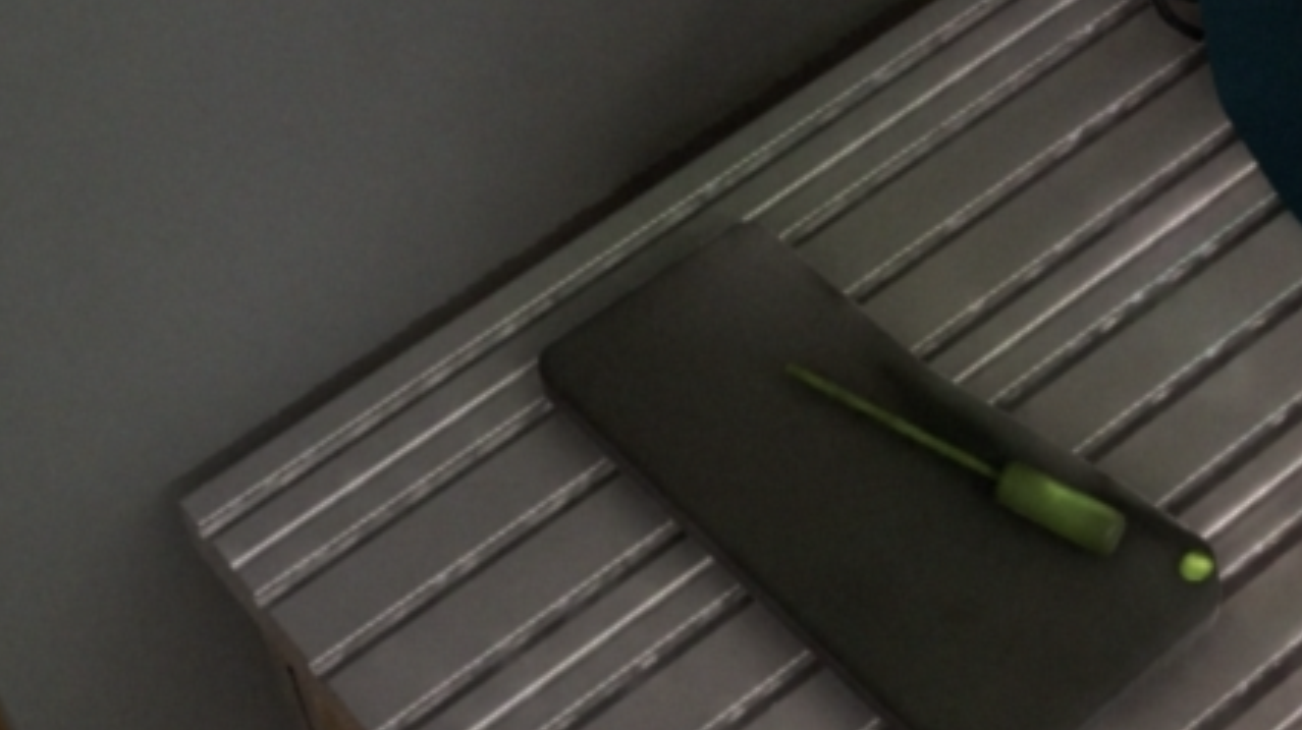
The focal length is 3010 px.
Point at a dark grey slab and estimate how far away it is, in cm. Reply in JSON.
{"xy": [997, 664], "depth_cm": 114.8}
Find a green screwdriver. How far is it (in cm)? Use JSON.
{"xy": [1052, 502], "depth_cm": 117.0}
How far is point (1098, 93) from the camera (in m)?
1.331
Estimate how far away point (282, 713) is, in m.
1.443
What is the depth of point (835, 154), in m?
1.310
